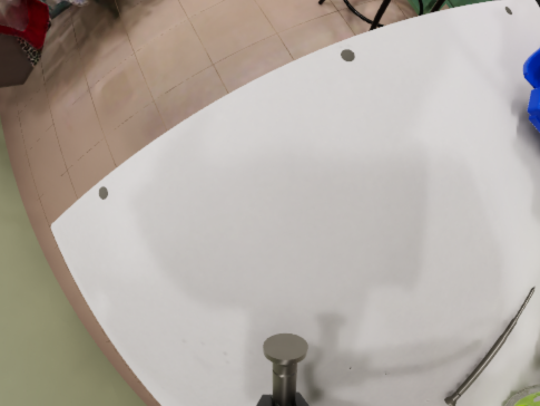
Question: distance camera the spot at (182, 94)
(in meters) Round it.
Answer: 1.09 meters

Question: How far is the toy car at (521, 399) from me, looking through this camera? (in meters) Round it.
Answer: 0.10 meters

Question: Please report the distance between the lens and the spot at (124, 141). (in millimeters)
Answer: 1130 millimeters

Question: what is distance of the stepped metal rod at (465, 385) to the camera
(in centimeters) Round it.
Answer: 12 centimeters

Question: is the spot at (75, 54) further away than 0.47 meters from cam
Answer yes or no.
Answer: yes

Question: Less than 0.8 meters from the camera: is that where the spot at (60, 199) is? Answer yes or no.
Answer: no

